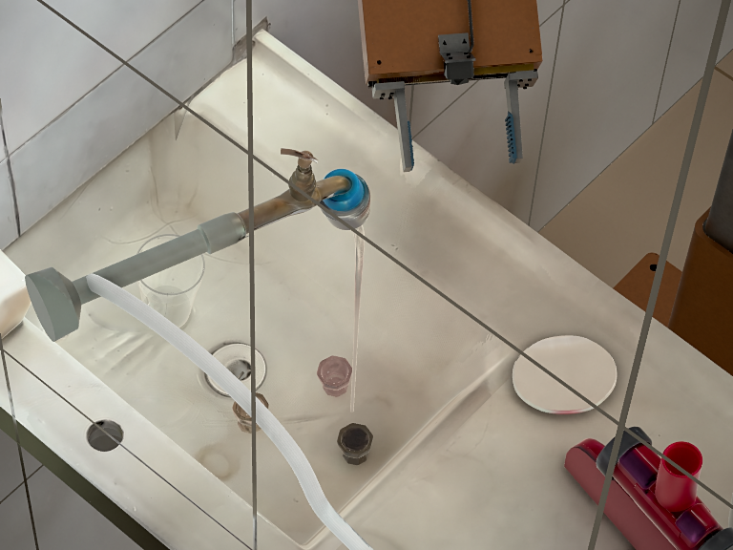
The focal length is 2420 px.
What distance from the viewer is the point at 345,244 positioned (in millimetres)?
2436

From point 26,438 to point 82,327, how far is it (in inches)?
7.18

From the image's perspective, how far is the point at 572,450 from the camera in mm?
2243

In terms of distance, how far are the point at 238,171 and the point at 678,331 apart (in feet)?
1.81

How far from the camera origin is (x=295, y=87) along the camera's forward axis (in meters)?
2.50

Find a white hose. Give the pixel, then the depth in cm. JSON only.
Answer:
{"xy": [116, 297], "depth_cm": 197.0}

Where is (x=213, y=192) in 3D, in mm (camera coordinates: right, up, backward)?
(-160, 86, -2518)

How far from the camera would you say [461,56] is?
2143mm

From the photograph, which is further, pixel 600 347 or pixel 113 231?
pixel 113 231

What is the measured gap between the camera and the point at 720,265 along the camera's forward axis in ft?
8.39

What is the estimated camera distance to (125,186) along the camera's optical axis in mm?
2505

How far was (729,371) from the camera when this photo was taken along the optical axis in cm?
268.0

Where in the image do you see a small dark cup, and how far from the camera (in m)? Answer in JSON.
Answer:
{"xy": [348, 436], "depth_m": 2.371}

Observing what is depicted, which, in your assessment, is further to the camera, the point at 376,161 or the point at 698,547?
the point at 376,161

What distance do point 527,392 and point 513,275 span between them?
142 millimetres

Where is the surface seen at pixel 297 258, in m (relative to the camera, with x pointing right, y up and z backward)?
(-0.071, 0.017, -2.480)

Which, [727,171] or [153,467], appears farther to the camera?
[727,171]

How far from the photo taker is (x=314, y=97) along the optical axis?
2.49 metres

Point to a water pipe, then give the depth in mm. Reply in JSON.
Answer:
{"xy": [194, 241], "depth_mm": 2028}

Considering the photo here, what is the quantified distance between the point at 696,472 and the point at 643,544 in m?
0.17

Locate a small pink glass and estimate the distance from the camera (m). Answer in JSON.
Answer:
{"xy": [334, 368], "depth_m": 2.428}
